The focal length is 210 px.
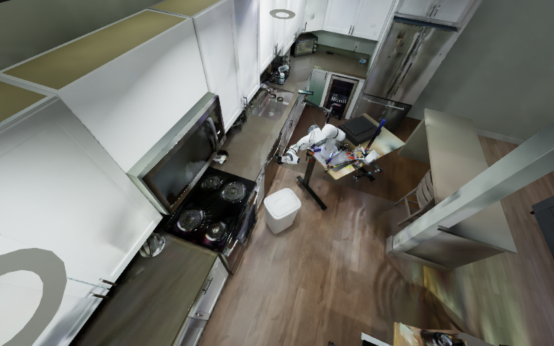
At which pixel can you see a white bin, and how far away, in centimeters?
[279, 205], 240.2 centimeters

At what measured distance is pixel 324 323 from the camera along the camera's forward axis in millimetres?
2246

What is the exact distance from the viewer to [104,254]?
3.487 ft

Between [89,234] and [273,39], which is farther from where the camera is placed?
[273,39]

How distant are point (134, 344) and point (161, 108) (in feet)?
4.934

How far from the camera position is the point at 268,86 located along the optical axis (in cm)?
325.0

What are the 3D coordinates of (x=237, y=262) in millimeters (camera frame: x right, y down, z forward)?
(-452, 1024, 2430)

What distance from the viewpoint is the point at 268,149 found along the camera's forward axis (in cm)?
245.7

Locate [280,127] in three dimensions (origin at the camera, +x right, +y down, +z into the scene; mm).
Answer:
(41, -585, 2701)

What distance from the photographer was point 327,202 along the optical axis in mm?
3127

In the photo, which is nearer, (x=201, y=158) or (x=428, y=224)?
(x=201, y=158)

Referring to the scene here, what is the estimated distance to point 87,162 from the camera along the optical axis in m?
0.849

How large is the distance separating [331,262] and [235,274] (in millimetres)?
1175

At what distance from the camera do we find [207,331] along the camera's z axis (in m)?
2.149

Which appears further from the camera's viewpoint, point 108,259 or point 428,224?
point 428,224

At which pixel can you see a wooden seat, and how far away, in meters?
[428,202], 2.449 meters

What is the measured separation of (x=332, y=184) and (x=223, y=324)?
90.26 inches

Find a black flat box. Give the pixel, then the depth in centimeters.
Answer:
(355,127), 274.9 centimeters

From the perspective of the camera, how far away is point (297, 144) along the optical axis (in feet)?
6.912

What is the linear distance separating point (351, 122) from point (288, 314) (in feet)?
7.959
